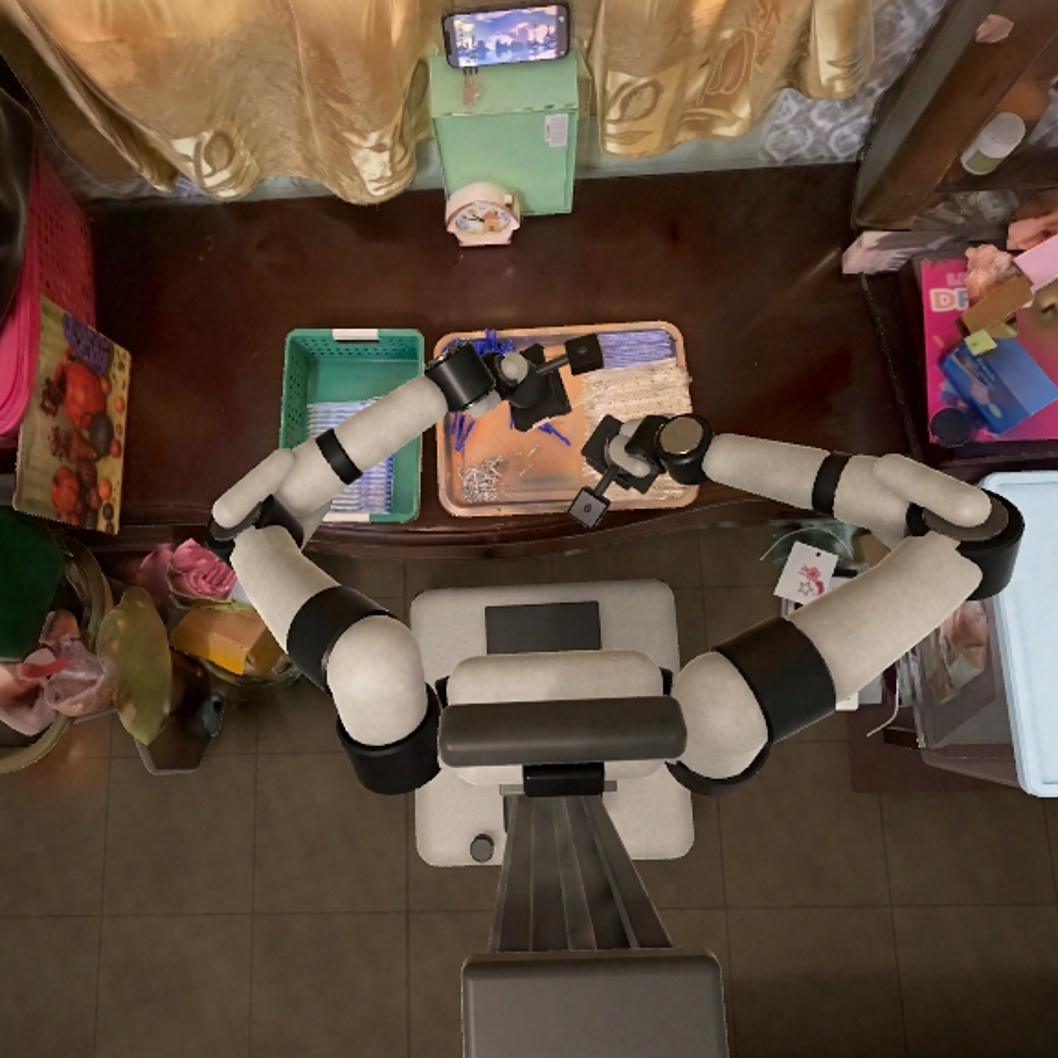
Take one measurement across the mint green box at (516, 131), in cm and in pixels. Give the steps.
Real span ≈ 19.9 cm
Edge pixels: (433, 131), (576, 131)
Apparent span = 576 − 433 = 143 px
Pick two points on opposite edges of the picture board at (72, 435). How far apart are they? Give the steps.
Real span ≈ 30.5 cm
Edge pixels: (64, 523), (84, 323)
Apparent span = √((84 − 64)² + (523 − 323)²) = 201 px
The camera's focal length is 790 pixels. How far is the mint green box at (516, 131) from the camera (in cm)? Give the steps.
Distance from the camera = focal length × real span / apparent span = 790 × 19.9 / 143 = 109.9 cm
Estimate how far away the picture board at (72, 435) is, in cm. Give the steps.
Distance from the camera = focal length × real span / apparent span = 790 × 30.5 / 201 = 119.9 cm
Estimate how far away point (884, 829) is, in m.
1.48
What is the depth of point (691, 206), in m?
1.28
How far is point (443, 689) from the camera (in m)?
0.74
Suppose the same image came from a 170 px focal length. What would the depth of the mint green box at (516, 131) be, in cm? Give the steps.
Distance from the camera = focal length × real span / apparent span = 170 × 19.9 / 143 = 23.7 cm
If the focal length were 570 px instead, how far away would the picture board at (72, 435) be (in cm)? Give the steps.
Distance from the camera = focal length × real span / apparent span = 570 × 30.5 / 201 = 86.5 cm
